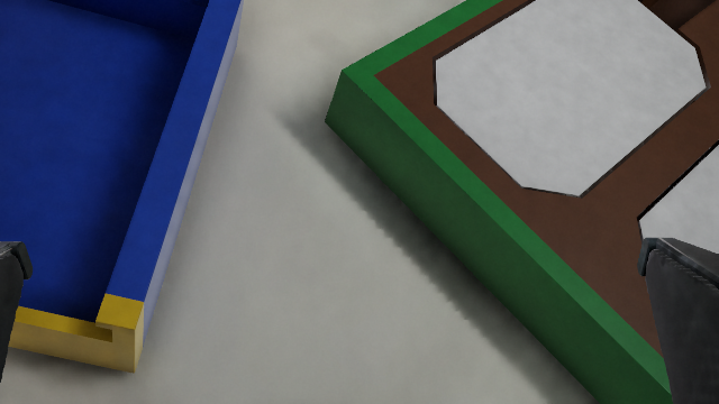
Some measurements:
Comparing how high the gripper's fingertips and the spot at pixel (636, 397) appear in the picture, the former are higher.
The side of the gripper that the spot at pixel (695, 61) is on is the right.
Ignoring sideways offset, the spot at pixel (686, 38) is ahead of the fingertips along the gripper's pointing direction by 5.6 in.
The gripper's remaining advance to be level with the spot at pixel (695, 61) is 5.3 in.
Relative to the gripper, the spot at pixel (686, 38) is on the right.
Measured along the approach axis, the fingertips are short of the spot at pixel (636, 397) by 1.5 in.
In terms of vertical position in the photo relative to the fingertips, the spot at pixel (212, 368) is further down.
